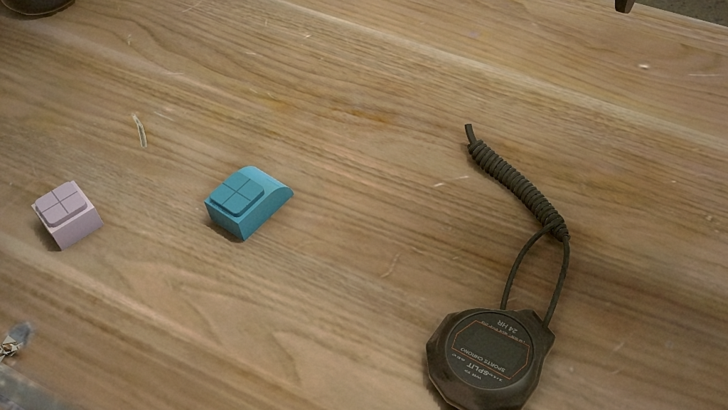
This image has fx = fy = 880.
Who's farther from the camera here, point (221,102) or the blue toy building block @ (234,213)?
[A] point (221,102)
[B] the blue toy building block @ (234,213)
A
which of point (492,383) and point (106,221) does the camera see from farther away
[A] point (106,221)
[B] point (492,383)
A
Depth comparison between point (178,69) and the purple toy building block @ (70,212): which is farther?
[A] point (178,69)
[B] the purple toy building block @ (70,212)
A
